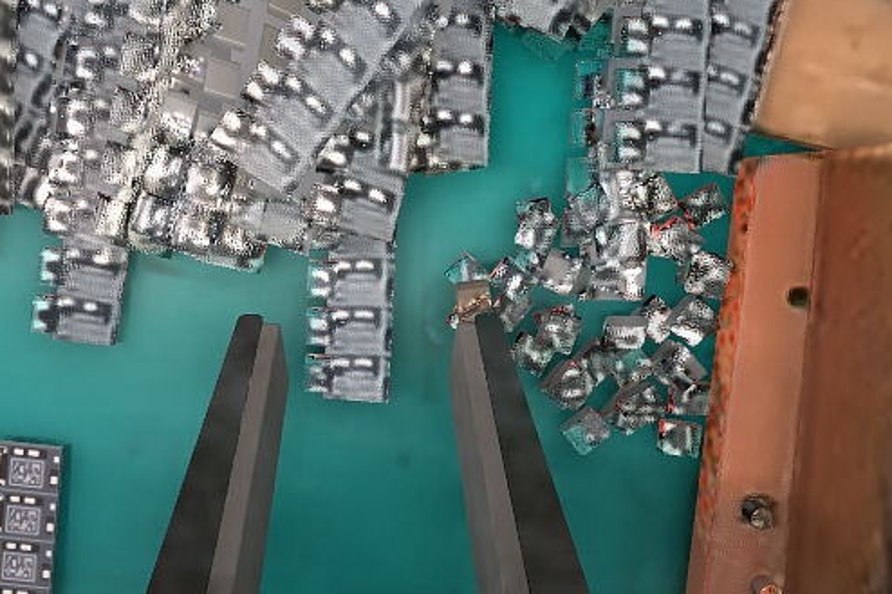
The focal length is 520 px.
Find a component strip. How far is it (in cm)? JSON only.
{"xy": [356, 269], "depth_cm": 11.4}
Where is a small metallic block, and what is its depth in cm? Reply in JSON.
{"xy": [676, 248], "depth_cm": 11.1}
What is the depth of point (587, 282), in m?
0.11
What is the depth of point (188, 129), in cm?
10.7
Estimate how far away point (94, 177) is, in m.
0.11
